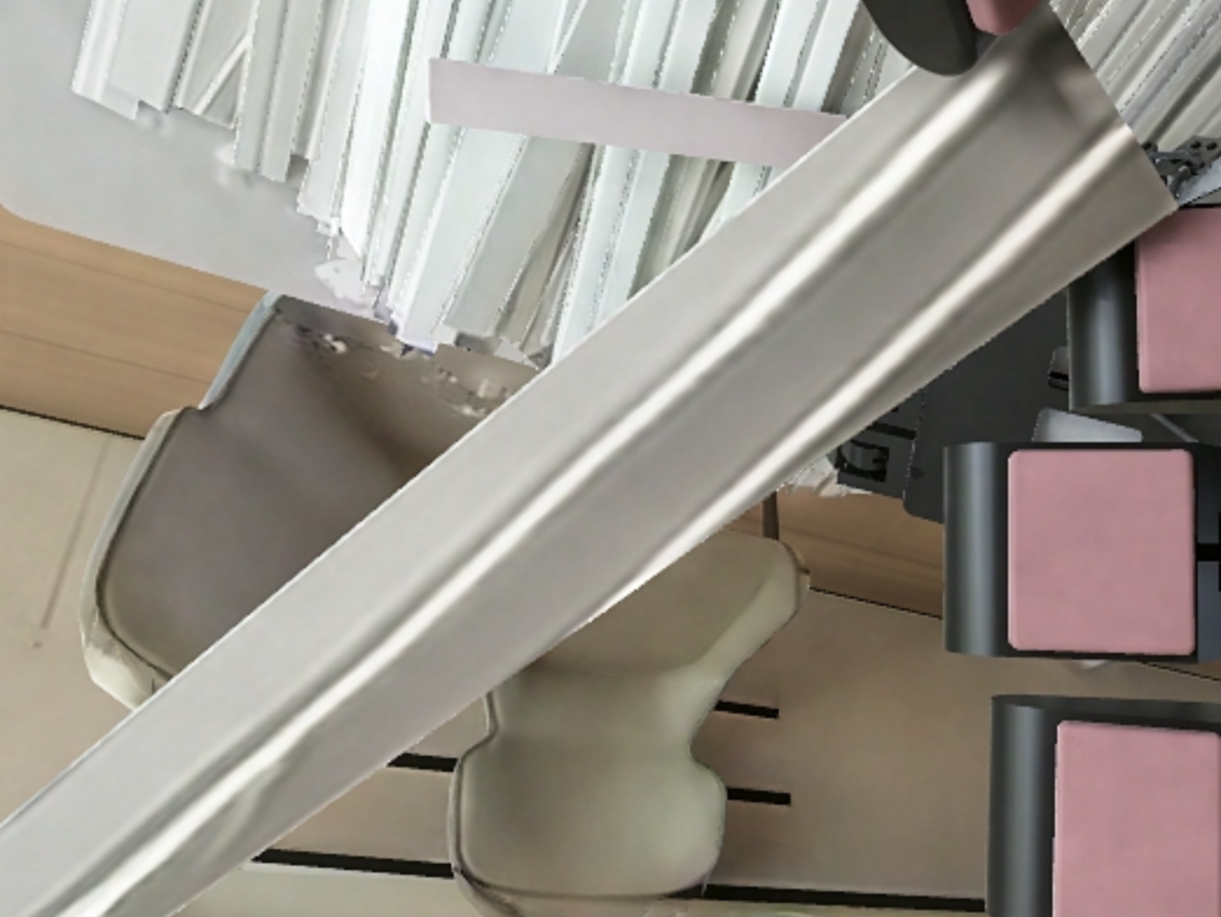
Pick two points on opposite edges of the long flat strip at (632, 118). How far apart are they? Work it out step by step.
True size ≈ 3.1 cm
Edges: (628, 147), (637, 86)
Apparent size = √((637 - 628)² + (147 - 86)²) = 62 px
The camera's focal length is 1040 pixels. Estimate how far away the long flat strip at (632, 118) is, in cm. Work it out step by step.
Depth = focal length × true size / apparent size = 1040 × 3.1 / 62 = 52.0 cm
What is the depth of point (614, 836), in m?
1.738
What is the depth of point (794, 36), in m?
0.504
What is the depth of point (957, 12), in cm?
10.3
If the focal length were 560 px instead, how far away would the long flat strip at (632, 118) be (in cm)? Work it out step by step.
Depth = focal length × true size / apparent size = 560 × 3.1 / 62 = 28.0 cm
